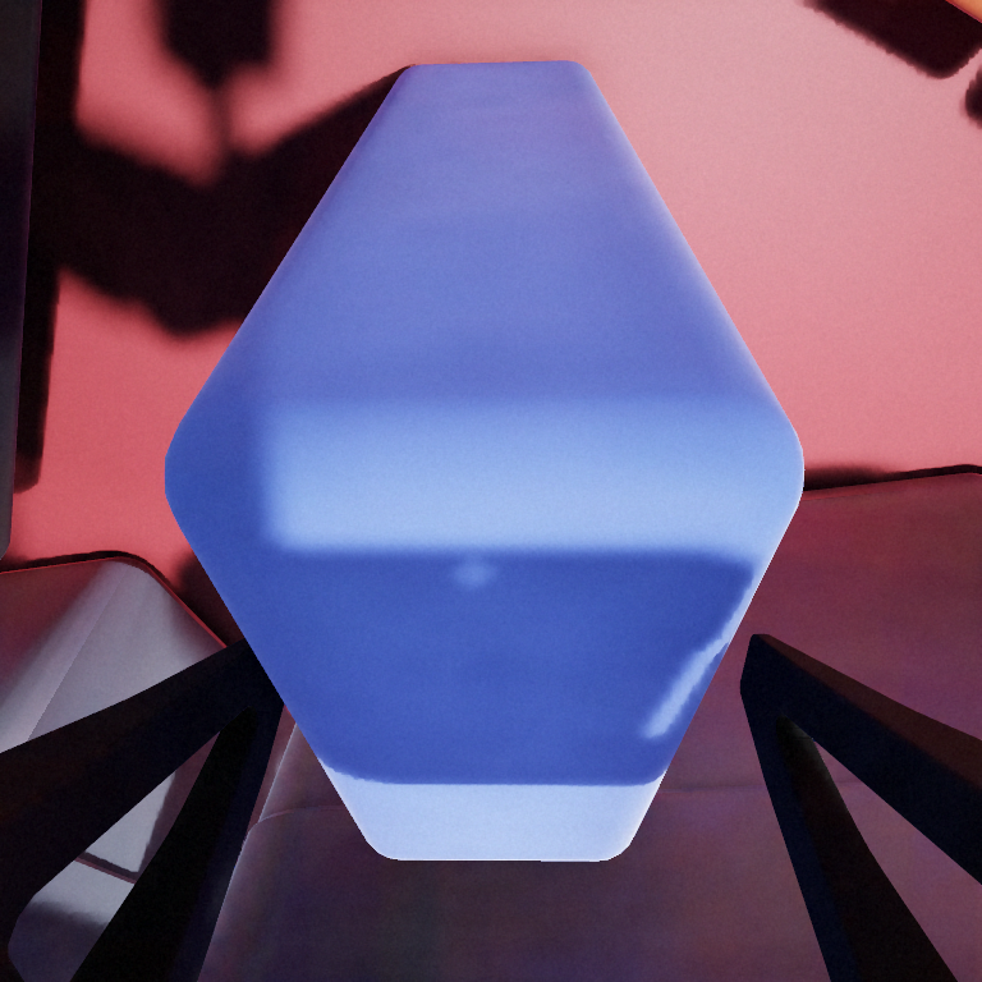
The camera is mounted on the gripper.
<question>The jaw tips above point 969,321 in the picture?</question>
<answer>no</answer>
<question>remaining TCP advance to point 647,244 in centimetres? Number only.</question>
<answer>1.1</answer>
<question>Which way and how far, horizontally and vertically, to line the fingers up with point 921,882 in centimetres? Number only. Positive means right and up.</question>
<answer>14.0, -12.6</answer>
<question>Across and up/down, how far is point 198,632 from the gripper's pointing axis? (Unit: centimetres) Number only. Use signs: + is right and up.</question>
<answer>-24.5, -22.4</answer>
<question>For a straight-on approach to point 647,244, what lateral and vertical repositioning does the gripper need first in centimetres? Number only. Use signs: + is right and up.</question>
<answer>2.0, 7.3</answer>
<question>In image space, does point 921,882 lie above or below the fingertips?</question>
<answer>below</answer>
